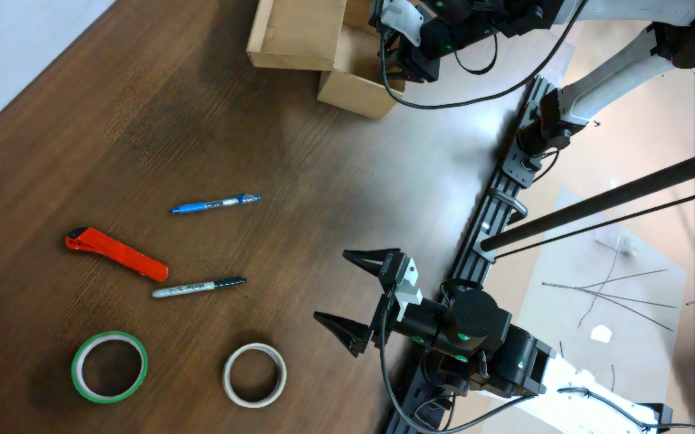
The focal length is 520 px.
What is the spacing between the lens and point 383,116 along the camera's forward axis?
96.9cm

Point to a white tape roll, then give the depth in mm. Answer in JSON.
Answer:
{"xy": [282, 379], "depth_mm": 762}

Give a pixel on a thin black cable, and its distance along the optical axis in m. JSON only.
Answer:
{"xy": [518, 250], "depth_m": 0.884}

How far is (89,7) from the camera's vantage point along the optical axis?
80.9cm

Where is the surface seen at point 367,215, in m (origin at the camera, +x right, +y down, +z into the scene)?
(0.036, -0.002, 0.919)

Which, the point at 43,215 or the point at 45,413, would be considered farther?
the point at 43,215

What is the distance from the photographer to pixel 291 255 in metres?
0.849

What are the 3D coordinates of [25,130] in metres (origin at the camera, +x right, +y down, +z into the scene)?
(-0.472, -0.127, 0.761)

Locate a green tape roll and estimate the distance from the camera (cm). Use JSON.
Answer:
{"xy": [110, 334], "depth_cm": 67.8}

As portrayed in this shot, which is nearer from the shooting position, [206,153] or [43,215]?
[43,215]

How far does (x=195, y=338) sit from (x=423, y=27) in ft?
1.841

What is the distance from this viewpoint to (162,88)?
2.803 feet

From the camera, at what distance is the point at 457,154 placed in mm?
1030

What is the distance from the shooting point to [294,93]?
0.939 m

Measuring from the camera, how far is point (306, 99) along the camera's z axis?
945 mm

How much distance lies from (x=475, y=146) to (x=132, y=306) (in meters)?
0.701

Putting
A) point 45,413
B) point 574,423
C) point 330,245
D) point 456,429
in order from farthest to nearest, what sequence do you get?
point 330,245 > point 574,423 > point 45,413 > point 456,429

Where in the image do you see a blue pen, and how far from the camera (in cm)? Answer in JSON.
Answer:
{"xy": [246, 199], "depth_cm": 83.8}

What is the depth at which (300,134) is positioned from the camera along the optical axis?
920 millimetres

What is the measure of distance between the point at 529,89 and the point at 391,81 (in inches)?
14.16

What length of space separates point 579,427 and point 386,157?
535 mm

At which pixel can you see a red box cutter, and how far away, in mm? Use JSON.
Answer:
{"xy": [80, 235], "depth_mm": 731}
